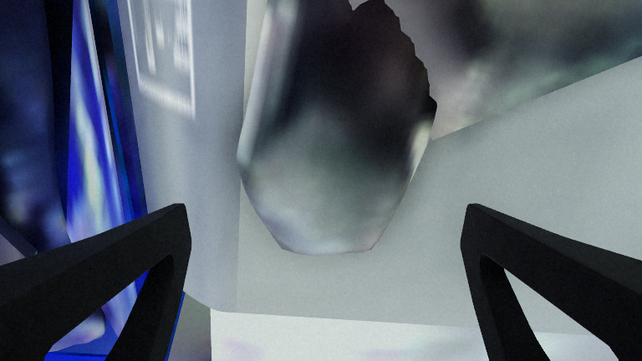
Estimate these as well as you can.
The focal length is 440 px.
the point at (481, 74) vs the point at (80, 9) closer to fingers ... point at (481, 74)
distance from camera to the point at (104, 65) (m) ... 0.173
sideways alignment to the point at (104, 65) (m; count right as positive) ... -0.086
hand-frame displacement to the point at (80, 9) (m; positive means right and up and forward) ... (-0.076, 0.048, 0.047)
